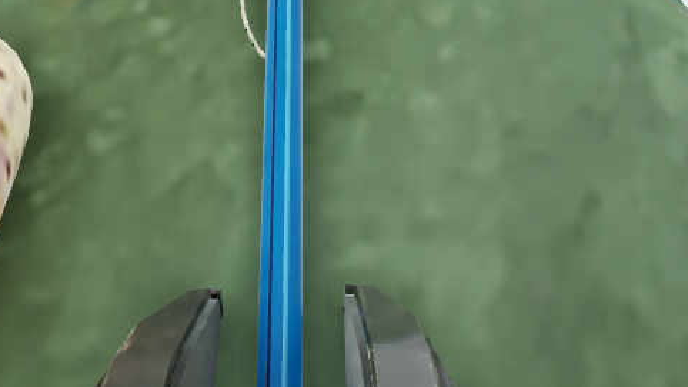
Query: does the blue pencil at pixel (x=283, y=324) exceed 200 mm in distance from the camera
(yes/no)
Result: no
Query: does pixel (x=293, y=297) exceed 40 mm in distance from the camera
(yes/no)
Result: yes
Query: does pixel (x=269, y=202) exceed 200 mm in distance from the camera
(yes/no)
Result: no
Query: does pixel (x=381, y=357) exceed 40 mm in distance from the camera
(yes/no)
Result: yes
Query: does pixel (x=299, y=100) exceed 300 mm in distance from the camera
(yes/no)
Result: no
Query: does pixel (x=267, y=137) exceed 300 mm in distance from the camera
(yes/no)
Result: no
